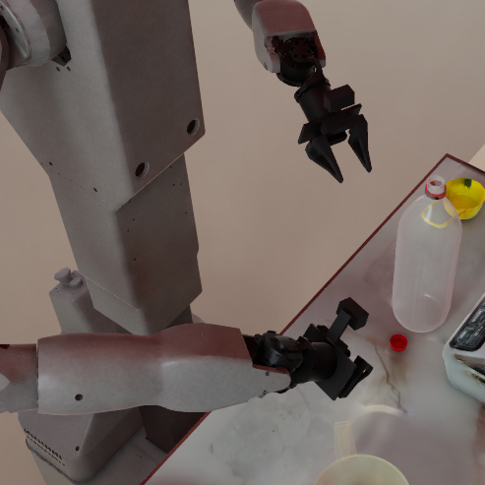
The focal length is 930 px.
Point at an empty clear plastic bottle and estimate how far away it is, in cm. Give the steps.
Position in the image: (429, 231)
Edge pixels: (395, 249), (457, 258)
Span in the image = sqrt((457 - 395)^2 + (258 - 249)^2) = 63 px
Actual span: about 10.0 cm
Distance = focal length * actual span / span in the image = 930 * 10.0 / 63 = 147.6 cm
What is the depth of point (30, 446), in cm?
226.8
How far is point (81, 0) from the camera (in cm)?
118.4
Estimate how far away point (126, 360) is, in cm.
119.8
